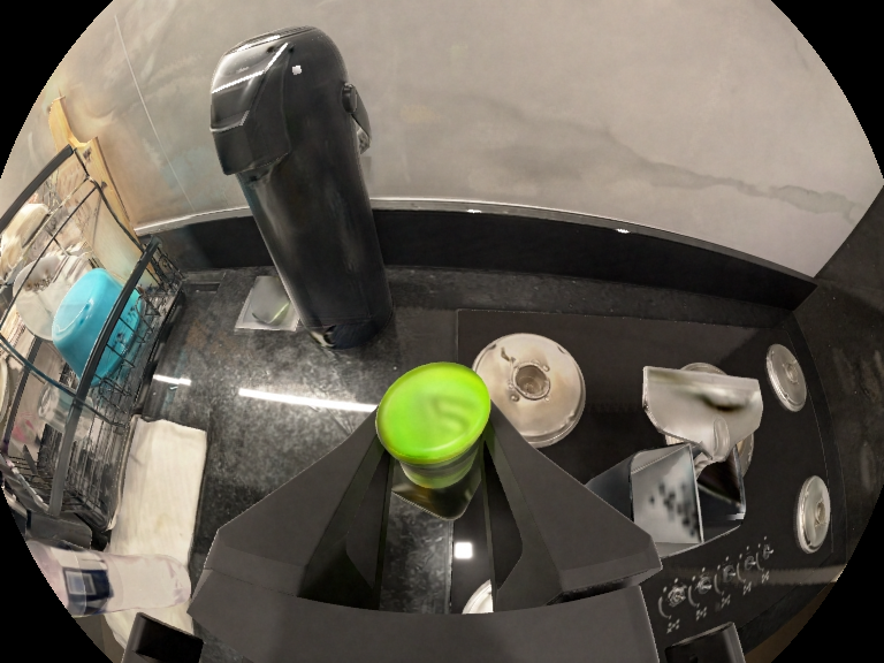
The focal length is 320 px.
Query: Estimate the vertical offset, in the gripper's own frame, from the end-effector axis to the white scraper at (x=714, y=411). Tell me briefly.
Result: Estimate: 6.6 centimeters down.
Query: Before grasping, in my camera's picture, do I need to go up or down to point straight at the white folded towel at (x=153, y=502)? Answer in a sentence.
Result: Go down.
Query: Exercise: find the lateral displacement from the fingertips to the black thermos flask at (x=304, y=192). Tell me briefly.
Result: Roughly 9.6 centimeters left.
Query: Estimate how much forward motion is left before the fingertips draw even with the white folded towel at (x=153, y=502). Tell me briefly.
Result: 1.6 centimeters in the pointing direction.
Query: Distance between end-effector fingertips and the black dish rack at (x=101, y=343)? Answer in a sentence.
Result: The gap is 44.8 centimeters.
Query: Does the TCP fall short of the white scraper after 3 centimeters along its heading?
Result: Yep.
